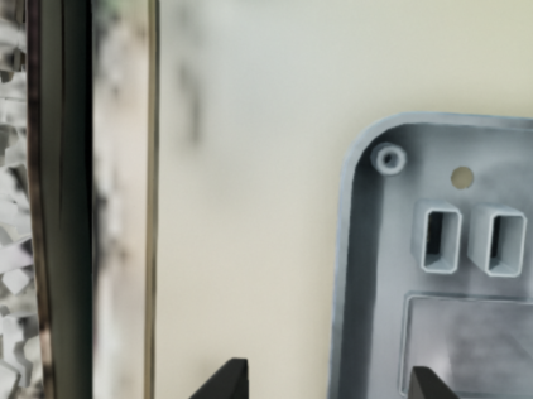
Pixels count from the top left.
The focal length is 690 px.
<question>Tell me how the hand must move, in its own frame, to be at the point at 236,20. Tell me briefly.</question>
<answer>You'd move 2.2 cm left, 4.7 cm up and 6.9 cm forward.</answer>
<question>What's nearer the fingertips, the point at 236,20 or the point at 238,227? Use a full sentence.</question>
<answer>Of the point at 236,20 and the point at 238,227, the one with less distance to the fingertips is the point at 238,227.</answer>
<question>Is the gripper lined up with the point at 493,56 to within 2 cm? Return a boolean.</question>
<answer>False</answer>
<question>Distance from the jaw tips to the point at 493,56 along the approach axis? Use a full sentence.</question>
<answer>Measured along the approach axis, the fingertips are short of the point at 493,56 by 6.7 cm.</answer>
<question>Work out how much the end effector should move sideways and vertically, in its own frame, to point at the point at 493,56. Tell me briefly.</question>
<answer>Move the gripper 3.6 cm right and 4.0 cm up.</answer>
